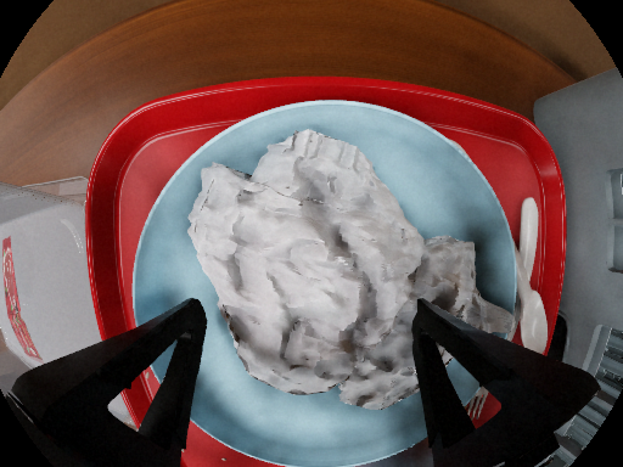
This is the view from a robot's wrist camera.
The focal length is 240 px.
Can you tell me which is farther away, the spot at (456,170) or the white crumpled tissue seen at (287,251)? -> the spot at (456,170)
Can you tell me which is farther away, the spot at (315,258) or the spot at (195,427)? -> the spot at (195,427)
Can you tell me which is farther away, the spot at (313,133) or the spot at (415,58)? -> the spot at (415,58)
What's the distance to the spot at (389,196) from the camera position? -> 3.7 inches
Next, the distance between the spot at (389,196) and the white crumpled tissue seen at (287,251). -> 1.9 inches
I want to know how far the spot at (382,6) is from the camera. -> 4.3 inches
